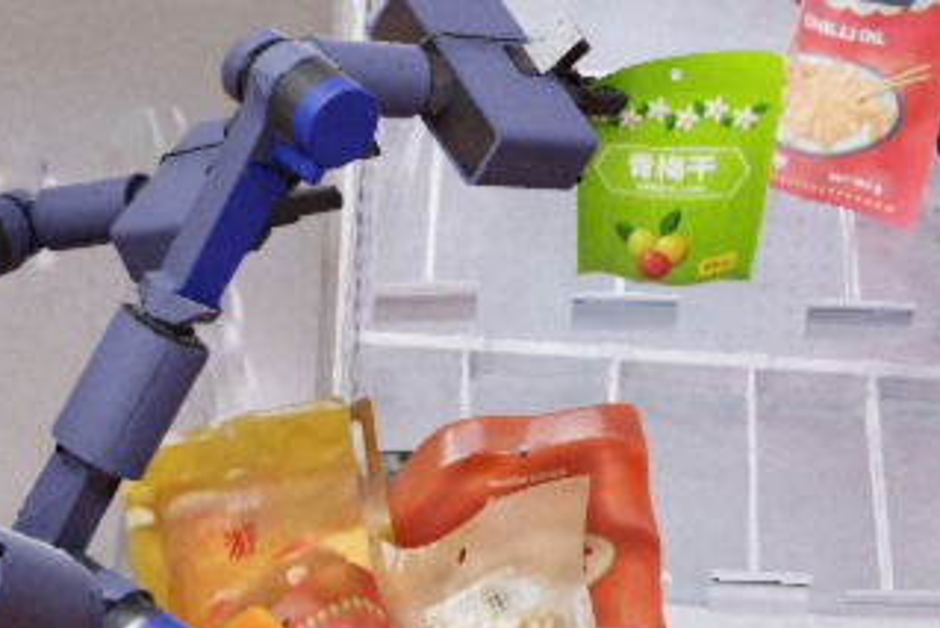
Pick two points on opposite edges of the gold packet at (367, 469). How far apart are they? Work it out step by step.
True size ≈ 10.2 cm
Edge pixels: (356, 401), (380, 539)
Apparent size = √((380 − 356)² + (539 − 401)²) = 140 px
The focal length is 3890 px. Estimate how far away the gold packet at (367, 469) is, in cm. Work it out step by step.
Distance from the camera = focal length × true size / apparent size = 3890 × 10.2 / 140 = 283.4 cm
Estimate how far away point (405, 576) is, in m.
2.749
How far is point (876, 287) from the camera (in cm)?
329.3
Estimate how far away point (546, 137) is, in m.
2.446
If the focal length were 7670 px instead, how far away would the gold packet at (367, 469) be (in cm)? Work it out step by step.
Distance from the camera = focal length × true size / apparent size = 7670 × 10.2 / 140 = 558.8 cm
